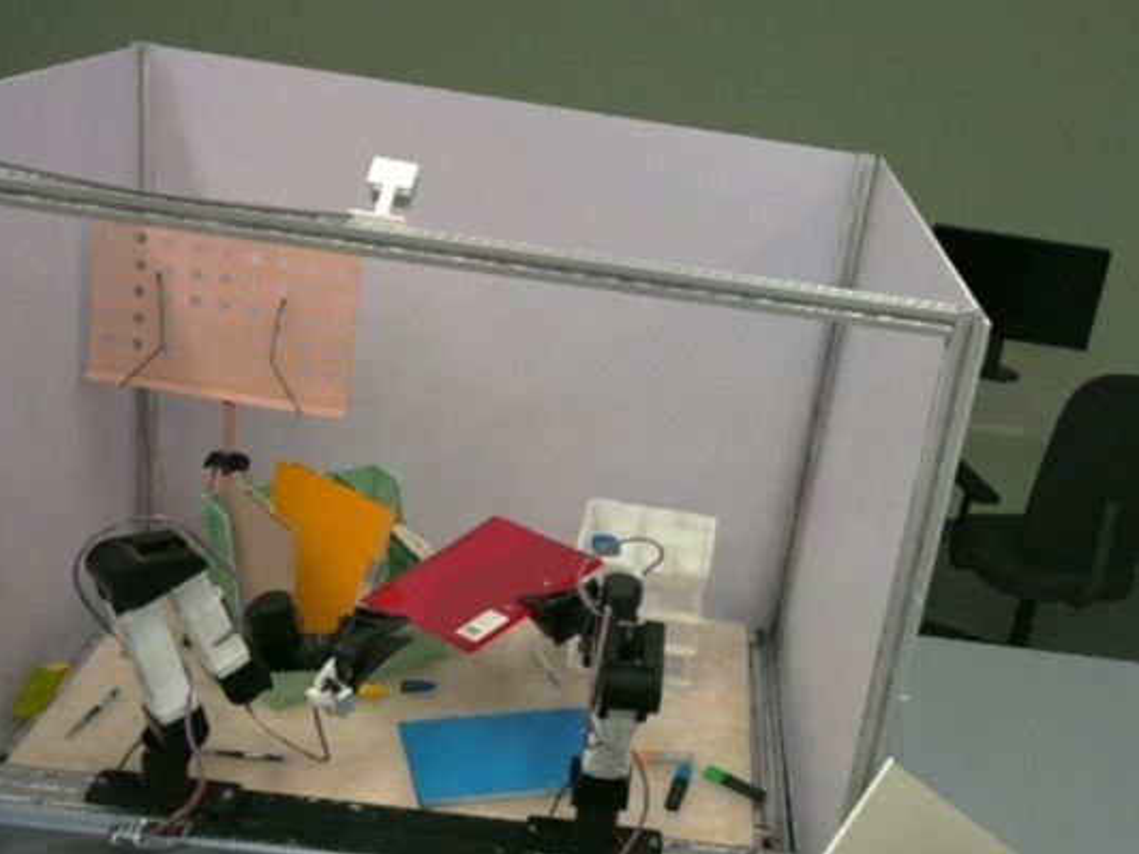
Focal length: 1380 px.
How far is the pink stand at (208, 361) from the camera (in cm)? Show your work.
Physical size ≈ 41.1 cm
Edge pixels: (90, 350), (348, 375)
Apparent size = sqrt((348 - 90)^2 + (375 - 350)^2) = 259 px
Depth = focal length * physical size / apparent size = 1380 * 41.1 / 259 = 219.0 cm
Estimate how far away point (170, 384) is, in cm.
223.5
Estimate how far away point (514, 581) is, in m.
2.213
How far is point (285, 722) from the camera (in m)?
2.183
